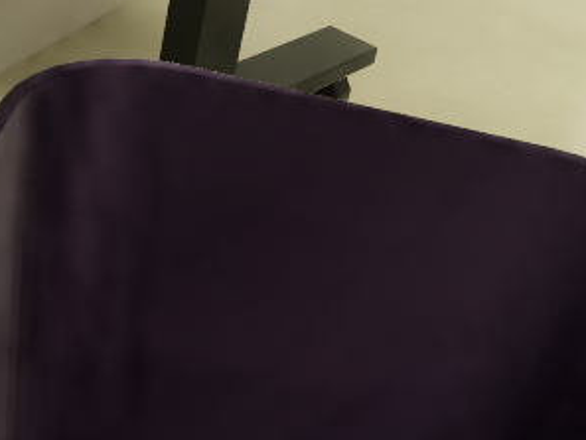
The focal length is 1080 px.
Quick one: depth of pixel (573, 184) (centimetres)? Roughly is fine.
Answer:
approximately 40 centimeters
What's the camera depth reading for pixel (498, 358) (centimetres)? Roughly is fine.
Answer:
approximately 43 centimeters
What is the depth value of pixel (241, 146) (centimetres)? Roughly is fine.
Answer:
approximately 40 centimeters
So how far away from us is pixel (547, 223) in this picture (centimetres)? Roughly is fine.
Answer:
approximately 41 centimeters
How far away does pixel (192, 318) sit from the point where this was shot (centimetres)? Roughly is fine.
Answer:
approximately 43 centimeters
